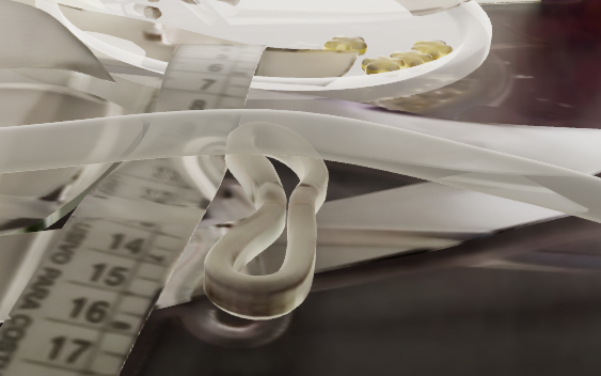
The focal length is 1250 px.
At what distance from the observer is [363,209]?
0.23 meters

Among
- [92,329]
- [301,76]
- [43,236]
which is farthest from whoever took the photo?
[301,76]

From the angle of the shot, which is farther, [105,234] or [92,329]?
[105,234]

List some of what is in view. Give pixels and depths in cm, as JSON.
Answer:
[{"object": "measuring tape", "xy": [70, 297], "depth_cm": 18.4}, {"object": "long translucent strip", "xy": [119, 136], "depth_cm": 19.9}]

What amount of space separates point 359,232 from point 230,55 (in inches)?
2.97

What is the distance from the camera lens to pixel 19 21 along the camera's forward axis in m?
0.25

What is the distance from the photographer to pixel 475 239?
228 millimetres

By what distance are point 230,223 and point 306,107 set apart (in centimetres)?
5.6

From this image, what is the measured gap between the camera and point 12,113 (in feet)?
0.79

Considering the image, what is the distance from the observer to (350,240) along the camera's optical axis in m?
0.22

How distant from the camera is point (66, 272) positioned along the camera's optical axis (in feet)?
0.62

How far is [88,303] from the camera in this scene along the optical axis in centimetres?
18.4

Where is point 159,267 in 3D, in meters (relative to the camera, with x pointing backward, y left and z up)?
(-0.195, 0.022, -0.012)

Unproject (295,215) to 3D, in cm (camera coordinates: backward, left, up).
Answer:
(-20.2, 0.1, -0.4)

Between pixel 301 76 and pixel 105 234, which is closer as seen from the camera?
pixel 105 234

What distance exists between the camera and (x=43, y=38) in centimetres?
25.0

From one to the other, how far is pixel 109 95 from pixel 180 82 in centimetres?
2.2

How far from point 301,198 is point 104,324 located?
0.04 m
